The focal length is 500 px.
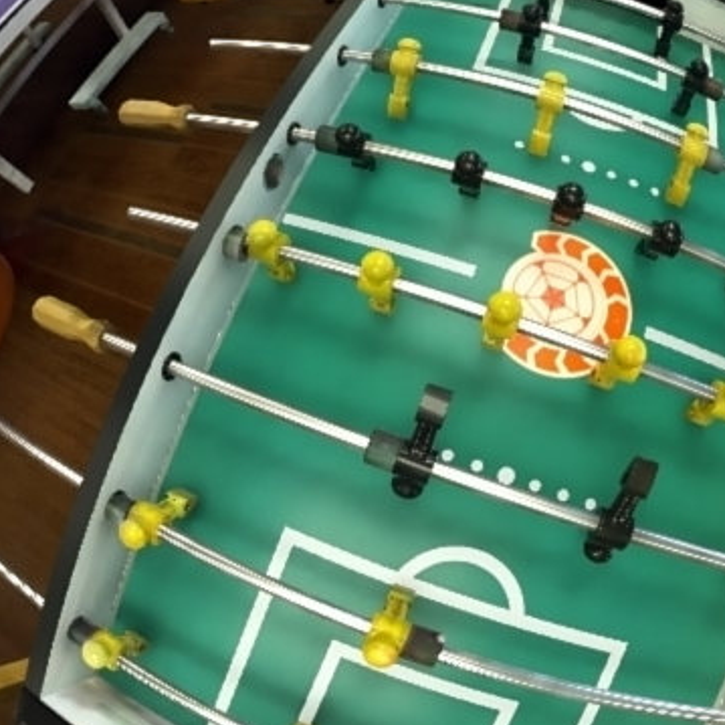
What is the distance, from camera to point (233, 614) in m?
0.467

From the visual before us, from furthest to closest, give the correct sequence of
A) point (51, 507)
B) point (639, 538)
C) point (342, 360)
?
1. point (51, 507)
2. point (342, 360)
3. point (639, 538)

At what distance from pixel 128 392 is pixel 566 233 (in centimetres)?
50.5

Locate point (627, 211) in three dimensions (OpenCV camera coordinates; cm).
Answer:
(32.7, -18.8, 53.7)

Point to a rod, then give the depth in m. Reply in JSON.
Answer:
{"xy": [386, 639], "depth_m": 0.358}

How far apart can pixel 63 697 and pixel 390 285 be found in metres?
0.556

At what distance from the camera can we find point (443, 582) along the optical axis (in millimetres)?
453

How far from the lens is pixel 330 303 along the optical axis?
0.549 metres

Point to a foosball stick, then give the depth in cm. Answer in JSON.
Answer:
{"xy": [513, 19], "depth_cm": 54.2}

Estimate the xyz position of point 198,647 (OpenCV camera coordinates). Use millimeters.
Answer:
(-179, 309, 460)

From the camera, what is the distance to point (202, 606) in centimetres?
47.3

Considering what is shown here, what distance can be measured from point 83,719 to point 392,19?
3.357 ft

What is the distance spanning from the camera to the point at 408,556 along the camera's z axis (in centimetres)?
46.5

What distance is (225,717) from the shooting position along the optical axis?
36.4cm

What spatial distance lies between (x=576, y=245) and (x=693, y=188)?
0.708 feet

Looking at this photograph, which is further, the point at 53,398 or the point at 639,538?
the point at 53,398

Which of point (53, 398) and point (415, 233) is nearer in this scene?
point (415, 233)

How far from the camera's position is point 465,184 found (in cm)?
48.6

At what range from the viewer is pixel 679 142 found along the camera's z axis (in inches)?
18.32
